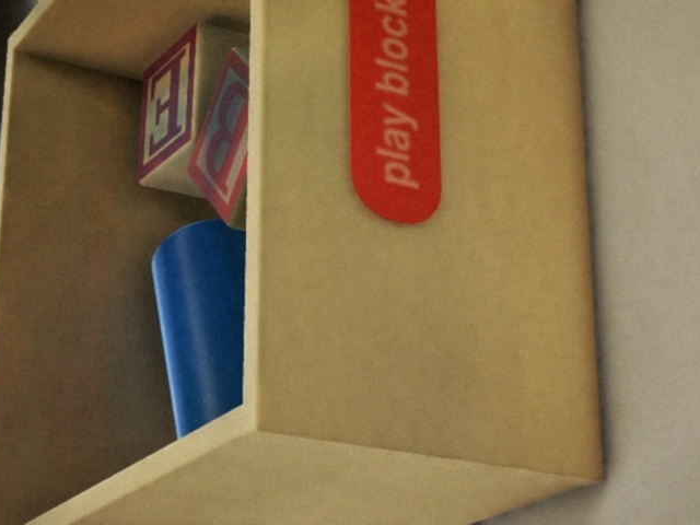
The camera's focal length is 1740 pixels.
**Question:** Work out which of pixel (86, 398) and pixel (481, 91) is closer to the camera.
(A) pixel (481, 91) (B) pixel (86, 398)
**Answer:** A

**Question:** Going by depth from the camera, is pixel (643, 251) the nearer one relative to pixel (217, 327)?
(A) Yes (B) No
**Answer:** A

**Question:** I want to know how far pixel (27, 224) is from pixel (217, 327).
(A) 14.3in (B) 4.1in (C) 7.6in (D) 2.2in
**Answer:** D

